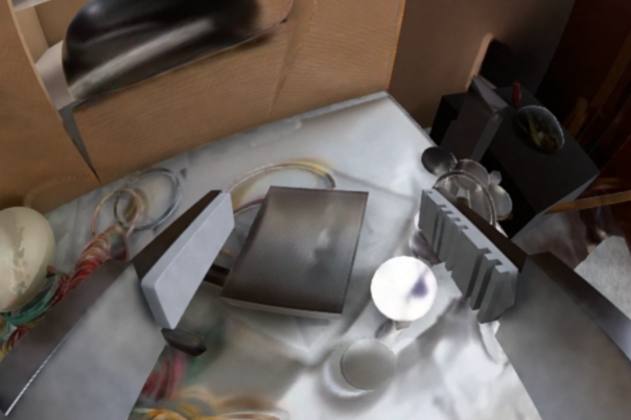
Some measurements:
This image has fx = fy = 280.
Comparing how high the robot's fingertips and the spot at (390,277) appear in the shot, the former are higher.
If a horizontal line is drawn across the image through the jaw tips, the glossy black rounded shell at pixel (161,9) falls above it.
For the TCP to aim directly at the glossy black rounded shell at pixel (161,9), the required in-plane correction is 0.052 meters left and 0.063 meters up.
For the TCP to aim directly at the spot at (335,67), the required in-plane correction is 0.005 meters right and 0.046 meters up.
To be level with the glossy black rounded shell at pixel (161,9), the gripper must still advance 0.005 meters.
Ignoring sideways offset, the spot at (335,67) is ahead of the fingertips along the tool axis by 0.064 meters.
